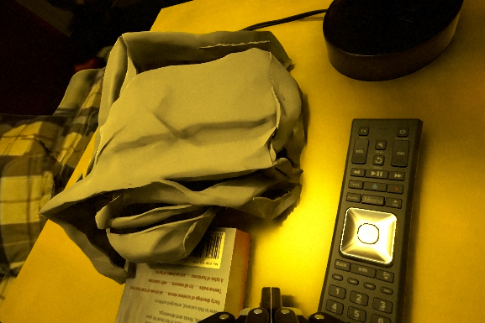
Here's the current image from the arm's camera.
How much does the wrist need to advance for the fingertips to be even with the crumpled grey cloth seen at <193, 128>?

15 millimetres

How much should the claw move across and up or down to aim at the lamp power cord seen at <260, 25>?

13 millimetres to the left, 306 millimetres up

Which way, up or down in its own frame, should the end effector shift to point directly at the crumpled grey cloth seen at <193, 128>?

up

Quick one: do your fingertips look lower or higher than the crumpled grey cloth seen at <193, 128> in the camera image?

lower

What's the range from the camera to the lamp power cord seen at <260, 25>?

336 millimetres

